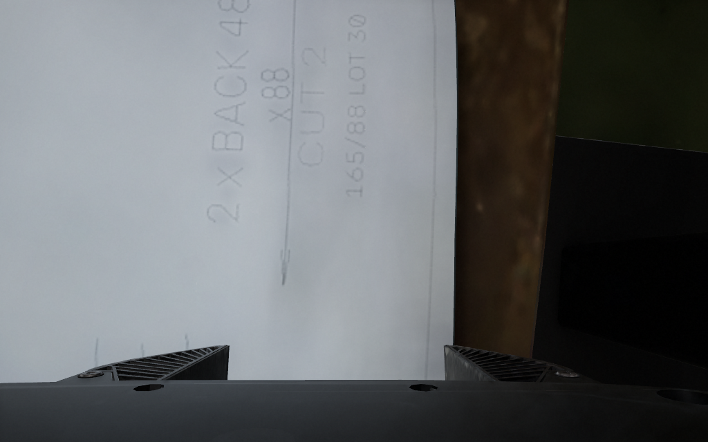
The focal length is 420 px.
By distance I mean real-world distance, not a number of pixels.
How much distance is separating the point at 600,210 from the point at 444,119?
0.692m

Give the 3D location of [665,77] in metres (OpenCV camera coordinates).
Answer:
(0.791, -0.366, 1.070)

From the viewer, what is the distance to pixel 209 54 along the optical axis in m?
0.223

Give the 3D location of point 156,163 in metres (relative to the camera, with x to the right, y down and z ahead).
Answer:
(-0.102, -0.030, 0.217)

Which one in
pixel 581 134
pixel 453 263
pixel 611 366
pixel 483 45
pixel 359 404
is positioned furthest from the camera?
pixel 581 134

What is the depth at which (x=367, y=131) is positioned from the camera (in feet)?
0.714

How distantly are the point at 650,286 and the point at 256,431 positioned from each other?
24.93 inches

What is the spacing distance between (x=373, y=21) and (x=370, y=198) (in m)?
0.095

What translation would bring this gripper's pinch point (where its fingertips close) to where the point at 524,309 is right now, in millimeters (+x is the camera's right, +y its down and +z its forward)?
(93, -12, 59)

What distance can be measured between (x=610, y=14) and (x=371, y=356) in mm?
1252

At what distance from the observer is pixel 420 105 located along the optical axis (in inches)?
8.54

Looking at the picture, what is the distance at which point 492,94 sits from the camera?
0.228m

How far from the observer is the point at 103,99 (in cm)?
22.1

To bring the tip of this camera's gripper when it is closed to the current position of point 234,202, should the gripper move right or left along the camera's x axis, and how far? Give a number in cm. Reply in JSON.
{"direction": "left", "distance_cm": 5.5}

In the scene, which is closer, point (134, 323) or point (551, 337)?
point (134, 323)

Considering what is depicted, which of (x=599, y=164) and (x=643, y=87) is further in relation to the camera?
(x=643, y=87)

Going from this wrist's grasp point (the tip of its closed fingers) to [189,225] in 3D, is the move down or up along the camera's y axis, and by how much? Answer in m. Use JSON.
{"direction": "up", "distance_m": 0.055}

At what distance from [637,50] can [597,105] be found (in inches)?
7.26

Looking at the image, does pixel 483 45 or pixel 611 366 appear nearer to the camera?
pixel 483 45

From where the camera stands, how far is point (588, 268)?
0.674 m

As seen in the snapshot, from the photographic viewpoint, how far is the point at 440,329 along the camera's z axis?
20.5cm

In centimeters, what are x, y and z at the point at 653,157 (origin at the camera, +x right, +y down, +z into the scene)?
(55.8, -11.9, 78.7)

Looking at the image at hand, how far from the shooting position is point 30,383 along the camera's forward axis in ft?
0.129

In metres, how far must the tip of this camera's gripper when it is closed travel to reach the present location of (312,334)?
0.054

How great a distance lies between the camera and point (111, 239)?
21.3cm

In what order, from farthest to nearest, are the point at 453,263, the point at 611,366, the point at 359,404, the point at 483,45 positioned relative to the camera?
1. the point at 611,366
2. the point at 483,45
3. the point at 453,263
4. the point at 359,404

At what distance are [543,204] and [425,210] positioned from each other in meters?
0.065
